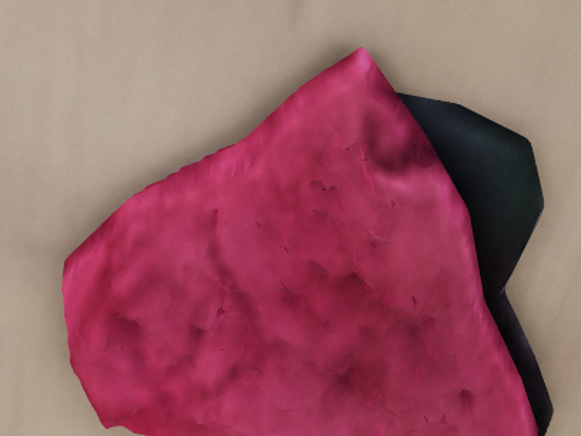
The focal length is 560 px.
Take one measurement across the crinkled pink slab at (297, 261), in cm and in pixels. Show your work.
Physical size ~ 15.2 cm
Opposite edges: (130, 198), (532, 351)
Size in the image = sqrt((532 - 130)**2 + (351 - 198)**2) = 430 px
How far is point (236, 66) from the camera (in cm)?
18.2
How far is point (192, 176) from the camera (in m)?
0.18
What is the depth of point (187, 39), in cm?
17.9
